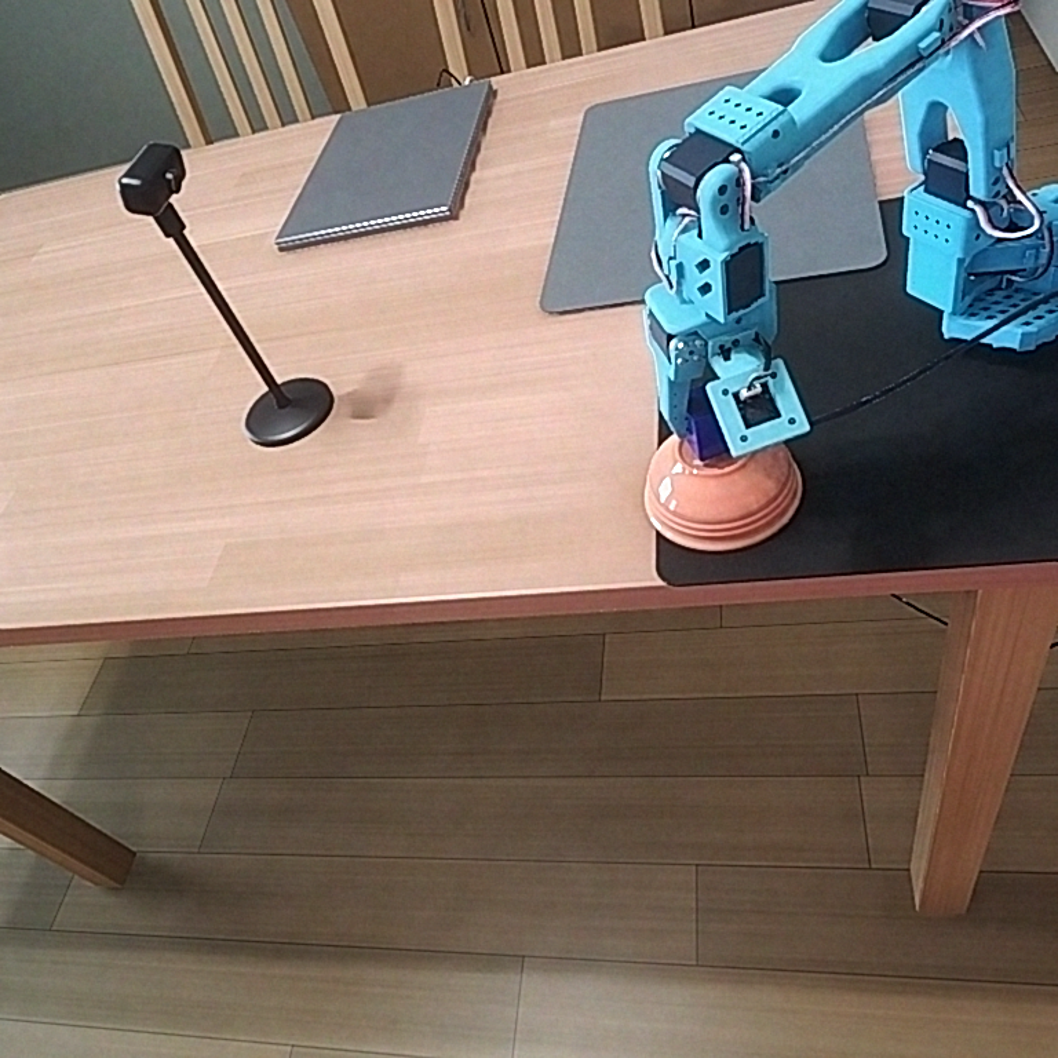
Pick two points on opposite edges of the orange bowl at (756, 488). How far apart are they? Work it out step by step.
Physical size ≈ 9.9 cm
Edge pixels: (646, 489), (800, 500)
Apparent size = sqrt((800 - 646)^2 + (500 - 489)^2) = 154 px
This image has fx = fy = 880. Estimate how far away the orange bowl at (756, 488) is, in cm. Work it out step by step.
Depth = focal length * physical size / apparent size = 880 * 9.9 / 154 = 56.6 cm
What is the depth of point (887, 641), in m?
1.31
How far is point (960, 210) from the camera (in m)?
0.53
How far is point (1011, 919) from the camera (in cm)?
104.1
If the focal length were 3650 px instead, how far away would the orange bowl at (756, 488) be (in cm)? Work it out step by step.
Depth = focal length * physical size / apparent size = 3650 * 9.9 / 154 = 234.6 cm
